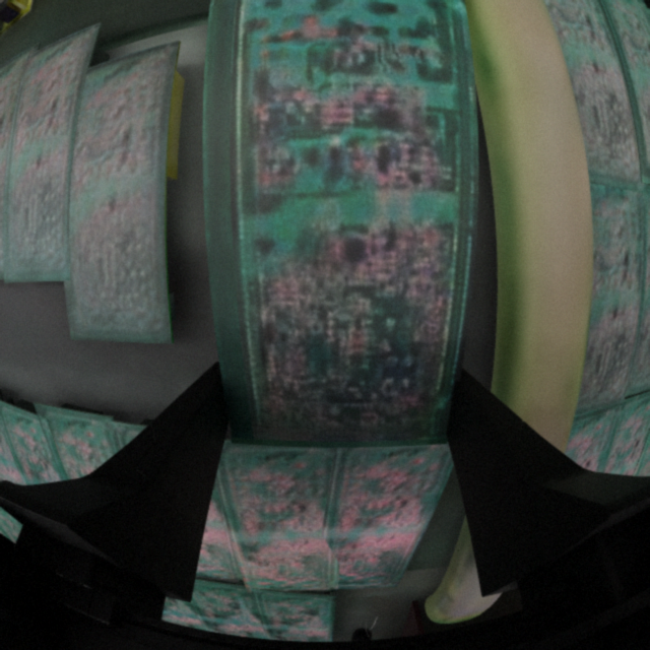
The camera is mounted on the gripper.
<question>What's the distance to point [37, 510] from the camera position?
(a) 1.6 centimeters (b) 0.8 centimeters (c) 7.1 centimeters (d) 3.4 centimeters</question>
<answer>(d) 3.4 centimeters</answer>
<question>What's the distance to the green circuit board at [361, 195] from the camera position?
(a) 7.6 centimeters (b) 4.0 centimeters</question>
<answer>(a) 7.6 centimeters</answer>
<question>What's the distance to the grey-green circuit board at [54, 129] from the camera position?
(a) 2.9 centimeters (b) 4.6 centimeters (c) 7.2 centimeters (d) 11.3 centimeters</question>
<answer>(d) 11.3 centimeters</answer>
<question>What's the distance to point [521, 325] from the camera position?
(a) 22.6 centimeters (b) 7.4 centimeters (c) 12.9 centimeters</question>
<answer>(c) 12.9 centimeters</answer>
